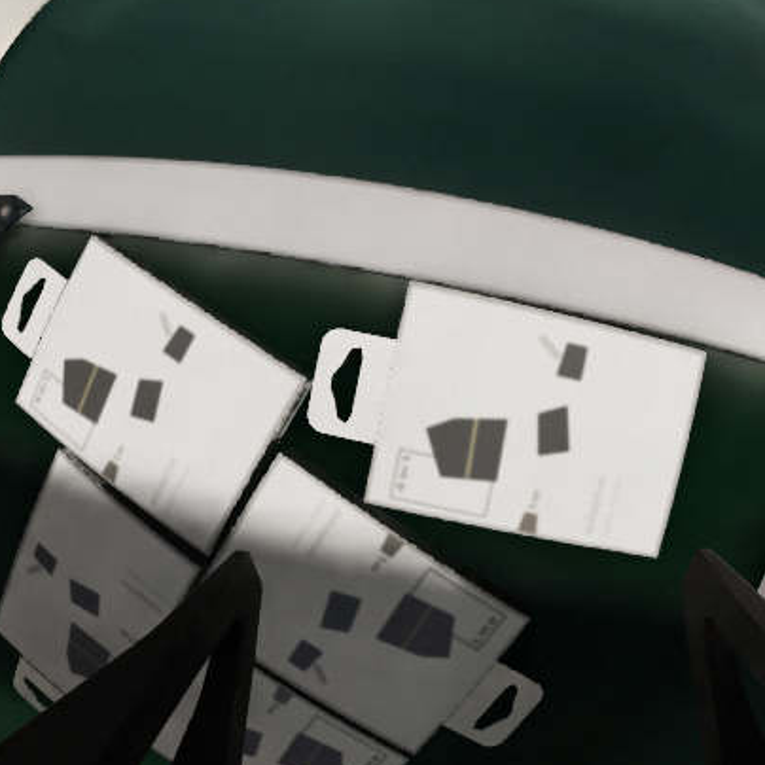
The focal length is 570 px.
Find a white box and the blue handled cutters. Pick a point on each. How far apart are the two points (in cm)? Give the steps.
White box: pixel (519, 400), depth: about 23.5 cm
Blue handled cutters: pixel (8, 209), depth: about 22.6 cm
Difference in the image plane: about 28.7 cm
Depth difference = 23.5 - 22.6 = 0.9 cm
Straight-line distance = sqrt(difference in the image plane^2 + depth difference^2) = sqrt(28.7^2 + 0.9^2) = 28.7 cm
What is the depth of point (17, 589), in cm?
23.6
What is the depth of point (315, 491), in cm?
23.6
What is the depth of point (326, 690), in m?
0.243
